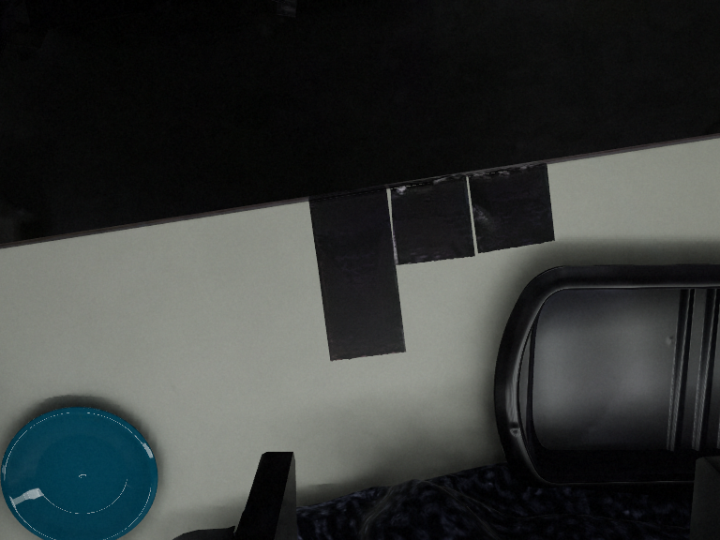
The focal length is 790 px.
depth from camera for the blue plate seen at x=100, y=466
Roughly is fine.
0.5m.

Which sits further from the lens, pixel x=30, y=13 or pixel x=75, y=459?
Pixel x=30, y=13.

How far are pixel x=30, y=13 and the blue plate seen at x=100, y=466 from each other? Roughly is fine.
0.8m.

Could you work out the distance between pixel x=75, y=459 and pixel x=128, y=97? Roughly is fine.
0.8m.

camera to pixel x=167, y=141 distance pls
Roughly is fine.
1.2m.

